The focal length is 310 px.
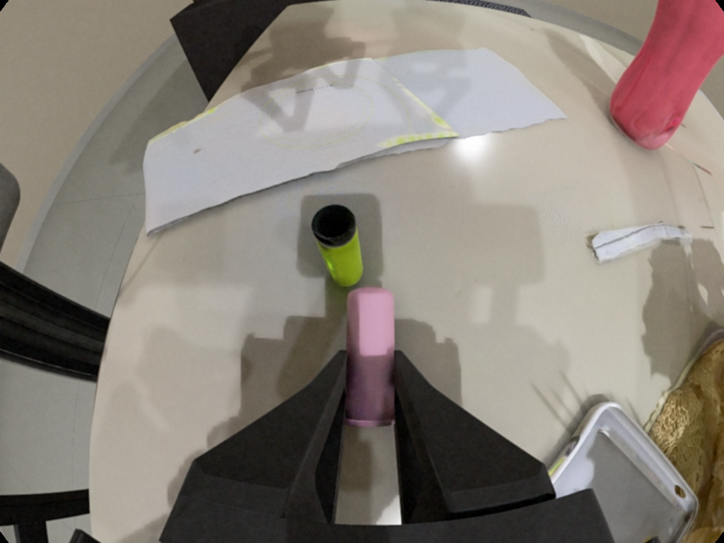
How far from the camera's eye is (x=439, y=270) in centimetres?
15.8

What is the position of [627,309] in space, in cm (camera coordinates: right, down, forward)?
(16.4, 2.3, 13.9)

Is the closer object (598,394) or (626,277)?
(598,394)

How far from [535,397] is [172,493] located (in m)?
0.199

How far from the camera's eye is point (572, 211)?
168 millimetres

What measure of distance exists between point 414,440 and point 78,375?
0.445m

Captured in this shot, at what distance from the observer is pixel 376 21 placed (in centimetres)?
29.3

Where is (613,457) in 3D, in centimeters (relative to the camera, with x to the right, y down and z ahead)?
(13.6, 10.0, 10.4)

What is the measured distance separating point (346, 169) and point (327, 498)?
0.577 feet

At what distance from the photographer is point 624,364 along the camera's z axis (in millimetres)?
127

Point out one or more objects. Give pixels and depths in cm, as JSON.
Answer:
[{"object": "white rectangular sheet", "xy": [246, 154], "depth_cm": 19.6}, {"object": "narrow white strip", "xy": [628, 238], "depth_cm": 15.5}, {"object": "lime green cylinder", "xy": [331, 227], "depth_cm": 13.1}, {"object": "pink cylinder", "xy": [368, 384], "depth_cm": 9.8}]

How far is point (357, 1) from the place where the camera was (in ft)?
1.105

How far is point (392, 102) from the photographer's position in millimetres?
209

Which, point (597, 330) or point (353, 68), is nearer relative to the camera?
point (597, 330)

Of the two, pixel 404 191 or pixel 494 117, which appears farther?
pixel 494 117

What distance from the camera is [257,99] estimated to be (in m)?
0.225

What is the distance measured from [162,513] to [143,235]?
184 mm

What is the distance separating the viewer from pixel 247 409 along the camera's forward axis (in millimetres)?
134
